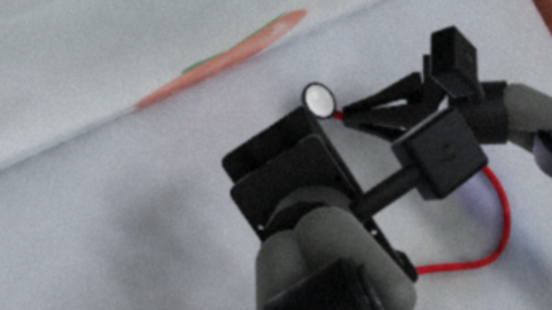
(1) quick q: the spot at pixel (393, 164) farther from cam than the spot at pixel (253, 4)? Return a boolean.
Solution: true
(2) What depth does the camera see the stethoscope hose at (443, 267) at? Tell me briefly.
Solution: Depth: 72.3 cm.
(3) need distance the stethoscope hose at (443, 267) to the spot at pixel (197, 206)
Tell me briefly.
Solution: Roughly 26.4 cm in a straight line.
(4) What is the distance between the camera and the spot at pixel (197, 206)? Tell me briefly.
Solution: Somewhere near 61.1 cm.
(5) Guess how far the spot at pixel (227, 269) is from the lens. Tell me briefly.
Solution: Roughly 60.8 cm.
